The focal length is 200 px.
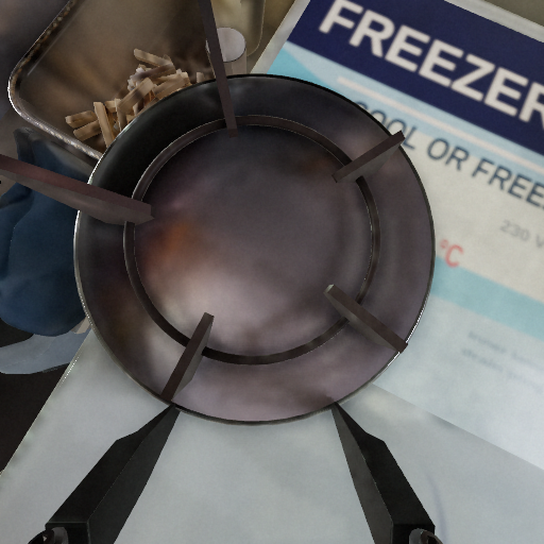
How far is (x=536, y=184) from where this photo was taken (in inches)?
5.51

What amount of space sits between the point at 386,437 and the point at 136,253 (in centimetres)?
19.1

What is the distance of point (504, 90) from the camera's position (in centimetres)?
14.8

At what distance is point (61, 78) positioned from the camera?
196 millimetres

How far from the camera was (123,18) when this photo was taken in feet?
0.706

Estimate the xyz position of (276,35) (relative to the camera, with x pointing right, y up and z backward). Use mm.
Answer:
(4, 182, -151)

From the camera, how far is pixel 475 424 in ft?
0.396

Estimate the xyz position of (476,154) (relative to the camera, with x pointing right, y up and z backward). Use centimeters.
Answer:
(14.8, 8.5, -14.2)

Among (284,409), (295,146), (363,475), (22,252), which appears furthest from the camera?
(22,252)

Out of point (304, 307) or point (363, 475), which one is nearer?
point (363, 475)

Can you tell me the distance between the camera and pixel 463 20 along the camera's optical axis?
155 mm

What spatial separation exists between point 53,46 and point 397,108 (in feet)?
1.028

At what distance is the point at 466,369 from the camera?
12.4 cm

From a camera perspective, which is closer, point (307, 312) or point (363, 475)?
point (363, 475)

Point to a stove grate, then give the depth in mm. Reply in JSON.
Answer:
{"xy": [61, 188], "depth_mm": 77}

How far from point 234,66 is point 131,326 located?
0.908 feet

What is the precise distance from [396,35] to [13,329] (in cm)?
108.4

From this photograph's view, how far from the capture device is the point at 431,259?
0.122 m
